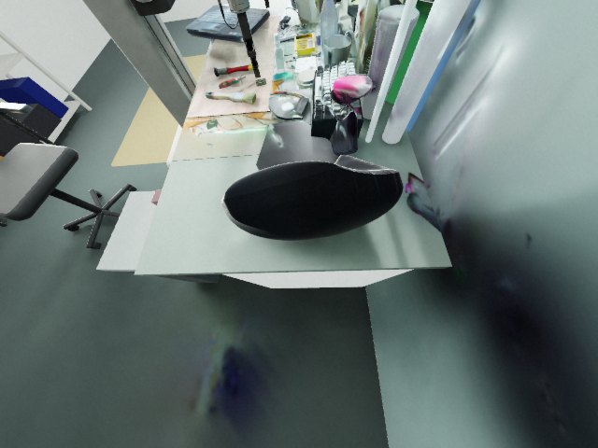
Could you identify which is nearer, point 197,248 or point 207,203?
point 197,248

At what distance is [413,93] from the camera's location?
0.392m

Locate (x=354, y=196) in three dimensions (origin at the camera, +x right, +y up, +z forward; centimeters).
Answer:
(7.8, 3.9, 25.8)

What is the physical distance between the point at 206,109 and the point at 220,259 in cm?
55.4

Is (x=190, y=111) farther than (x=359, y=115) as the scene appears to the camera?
Yes

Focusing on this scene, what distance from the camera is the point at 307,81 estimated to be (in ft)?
2.074

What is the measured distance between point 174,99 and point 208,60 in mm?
346

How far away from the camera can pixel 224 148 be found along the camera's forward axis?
56.9 cm

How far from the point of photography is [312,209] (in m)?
0.286

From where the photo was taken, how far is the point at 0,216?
0.906m

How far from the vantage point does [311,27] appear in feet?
2.596

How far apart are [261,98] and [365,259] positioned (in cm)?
63.7

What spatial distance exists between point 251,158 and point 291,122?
0.163 meters

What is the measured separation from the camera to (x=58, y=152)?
1044 mm

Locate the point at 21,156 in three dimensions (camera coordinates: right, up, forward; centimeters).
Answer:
(-160.8, 39.3, 106.3)

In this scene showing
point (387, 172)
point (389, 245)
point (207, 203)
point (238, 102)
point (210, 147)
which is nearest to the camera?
point (387, 172)

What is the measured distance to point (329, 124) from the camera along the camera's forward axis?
479mm
